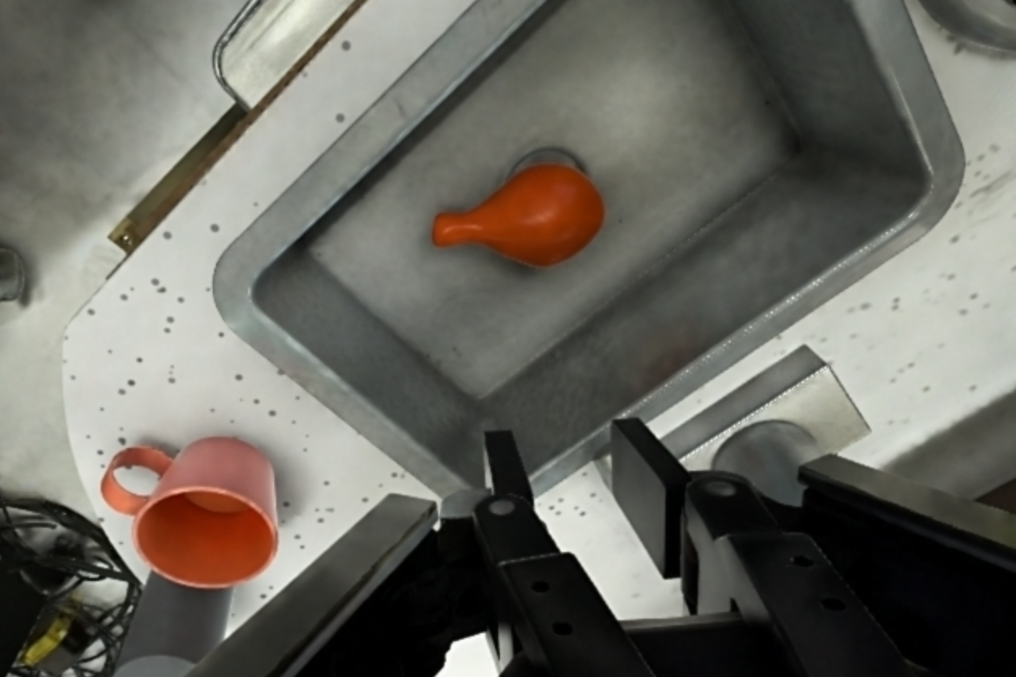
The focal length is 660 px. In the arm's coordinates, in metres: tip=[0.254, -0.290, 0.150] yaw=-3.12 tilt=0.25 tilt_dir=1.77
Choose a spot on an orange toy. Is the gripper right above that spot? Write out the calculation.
Orange toy: at (546, 231)
Where the gripper would land: (473, 231)
Offset right in the image ≈ 0.030 m
Offset up in the image ≈ 0.000 m
Image right, in the arm's axes = (cos(yaw), sin(yaw)) = (cos(-3.12), sin(-3.12)) = (-1.000, -0.022)
Image up, in the arm's axes = (-sin(yaw), cos(yaw)) = (0.022, -1.000)
Move = offset right × image right + offset up × image up = 0.030 × (-1.000, -0.022) + 0.000 × (0.022, -1.000) = (-0.030, -0.001) m
New position = tip + move = (0.254, -0.290) + (-0.030, -0.001) = (0.224, -0.291) m
Length of the move = √((-0.030)² + (-0.001)²) = 0.030 m
Lined up (within 0.02 m)? 0.030 ≥ 0.02, so no
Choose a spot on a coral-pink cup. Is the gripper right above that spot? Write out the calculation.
Coral-pink cup: at (200, 536)
Where the gripper would land: (473, 231)
Offset right in the image ≈ -0.139 m
Offset up in the image ≈ -0.105 m
Image right, in the arm's axes = (cos(yaw), sin(yaw)) = (cos(-3.12), sin(-3.12)) = (-1.000, -0.022)
Image up, in the arm's axes = (-sin(yaw), cos(yaw)) = (0.022, -1.000)
Move = offset right × image right + offset up × image up = -0.139 × (-1.000, -0.022) + (-0.105) × (0.022, -1.000) = (0.137, 0.108) m
New position = tip + move = (0.254, -0.290) + (0.137, 0.108) = (0.391, -0.182) m
Length of the move = √(0.137² + 0.108²) = 0.174 m
Lined up (within 0.02 m)? 0.174 ≥ 0.02, so no
